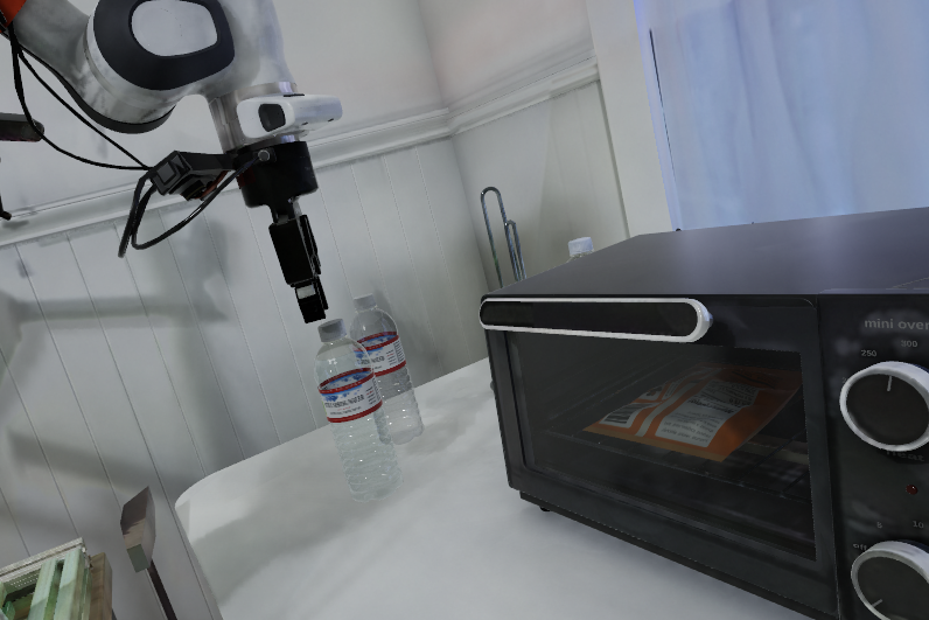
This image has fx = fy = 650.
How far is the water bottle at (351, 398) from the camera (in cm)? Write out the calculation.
Physical span ≈ 17.8 cm
Edges: (334, 339), (380, 499)
Apparent span = √((380 − 334)² + (499 − 339)²) = 166 px
Distance = focal length × physical span / apparent span = 650 × 17.8 / 166 = 69.7 cm
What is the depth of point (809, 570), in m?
0.368
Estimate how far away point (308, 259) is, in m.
0.615
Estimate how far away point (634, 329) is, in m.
0.387
